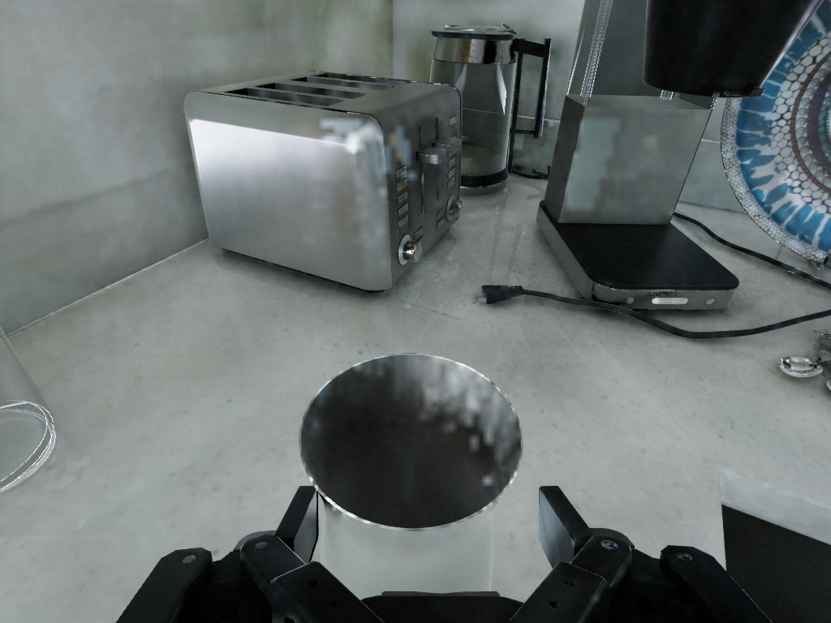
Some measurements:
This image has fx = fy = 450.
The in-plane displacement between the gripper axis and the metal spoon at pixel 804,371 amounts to 0.373 meters to the right and 0.002 meters up.
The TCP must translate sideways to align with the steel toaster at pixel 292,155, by 0.132 meters to the left.
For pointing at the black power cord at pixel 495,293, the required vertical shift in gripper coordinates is up.
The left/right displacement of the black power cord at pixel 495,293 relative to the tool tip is 0.087 meters to the right.
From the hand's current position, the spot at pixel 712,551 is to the right.
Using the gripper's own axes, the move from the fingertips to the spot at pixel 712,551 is 0.188 meters to the right, 0.087 meters down and 0.100 meters forward.
